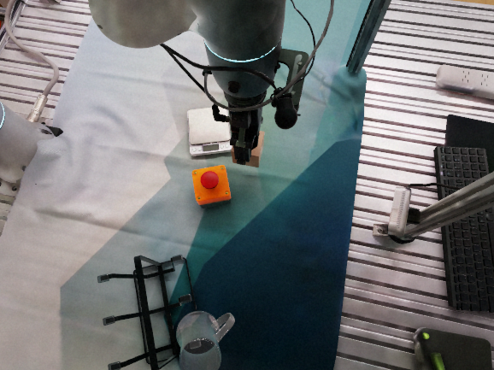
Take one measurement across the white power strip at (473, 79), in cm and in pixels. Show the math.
Physical span ≈ 6.3 cm
Endpoints: (471, 94), (475, 70)
Span in the image = √((475 − 471)² + (94 − 70)²) = 24 px
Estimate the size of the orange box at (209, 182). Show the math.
Physical span ≈ 9.4 cm
Endpoints: (207, 167), (214, 206)
Span in the image = √((214 − 207)² + (206 − 167)²) = 40 px
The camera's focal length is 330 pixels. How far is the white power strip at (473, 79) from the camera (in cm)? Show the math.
Depth = focal length × physical span ÷ span in the image = 330 × 6.3 ÷ 24 = 86.6 cm
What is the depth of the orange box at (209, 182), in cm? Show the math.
Depth = focal length × physical span ÷ span in the image = 330 × 9.4 ÷ 40 = 77.5 cm
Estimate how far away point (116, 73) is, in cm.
91.7
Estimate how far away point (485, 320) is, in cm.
68.3
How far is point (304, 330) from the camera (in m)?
0.70
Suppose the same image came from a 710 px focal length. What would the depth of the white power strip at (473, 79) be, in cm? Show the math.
Depth = focal length × physical span ÷ span in the image = 710 × 6.3 ÷ 24 = 186.4 cm
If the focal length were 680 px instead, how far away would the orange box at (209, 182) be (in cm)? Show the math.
Depth = focal length × physical span ÷ span in the image = 680 × 9.4 ÷ 40 = 159.8 cm
